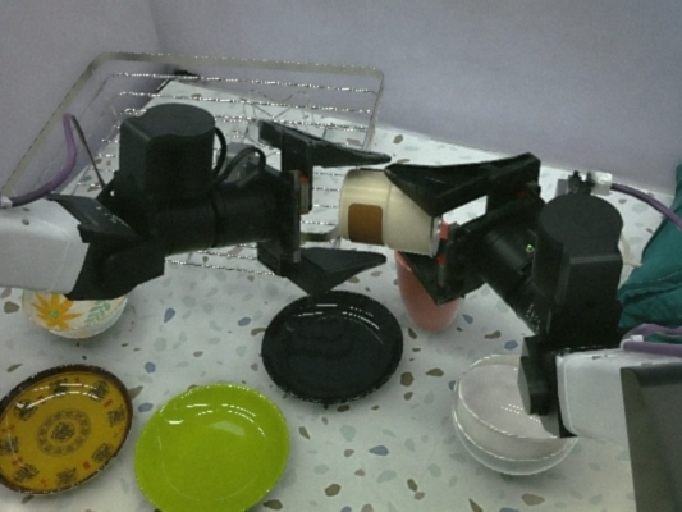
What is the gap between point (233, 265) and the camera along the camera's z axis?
3.319 ft

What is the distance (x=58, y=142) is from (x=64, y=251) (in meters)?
0.597

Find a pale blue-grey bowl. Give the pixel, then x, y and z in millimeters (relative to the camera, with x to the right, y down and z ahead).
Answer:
[504,466], at (144, 186, 746)

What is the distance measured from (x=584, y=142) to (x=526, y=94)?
9.8 centimetres

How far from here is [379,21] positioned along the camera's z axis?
3.577ft

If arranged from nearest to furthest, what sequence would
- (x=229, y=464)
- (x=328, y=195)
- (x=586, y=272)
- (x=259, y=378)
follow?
1. (x=586, y=272)
2. (x=229, y=464)
3. (x=259, y=378)
4. (x=328, y=195)

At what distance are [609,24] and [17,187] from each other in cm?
76.0

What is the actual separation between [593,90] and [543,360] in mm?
538

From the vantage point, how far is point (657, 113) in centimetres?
101.4

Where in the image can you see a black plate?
(330, 336)

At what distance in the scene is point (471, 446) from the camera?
756 millimetres

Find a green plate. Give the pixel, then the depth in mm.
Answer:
[186, 472], 817 mm

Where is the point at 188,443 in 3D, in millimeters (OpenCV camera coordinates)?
(-152, 187, 839)

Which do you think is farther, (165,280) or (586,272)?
(165,280)

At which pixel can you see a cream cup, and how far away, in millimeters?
[361, 214], 723 millimeters

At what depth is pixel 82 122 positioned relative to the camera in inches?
46.40

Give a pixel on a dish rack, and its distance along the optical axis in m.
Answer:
(62, 109), 1.070 m

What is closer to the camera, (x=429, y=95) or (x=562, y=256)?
(x=562, y=256)

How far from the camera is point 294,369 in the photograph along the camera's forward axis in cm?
89.5

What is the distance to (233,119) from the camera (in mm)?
1211

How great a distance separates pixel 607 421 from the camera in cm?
49.8

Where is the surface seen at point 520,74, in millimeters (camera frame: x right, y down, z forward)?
(224, -226, 1057)

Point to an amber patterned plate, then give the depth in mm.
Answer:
[72, 428], 862 mm
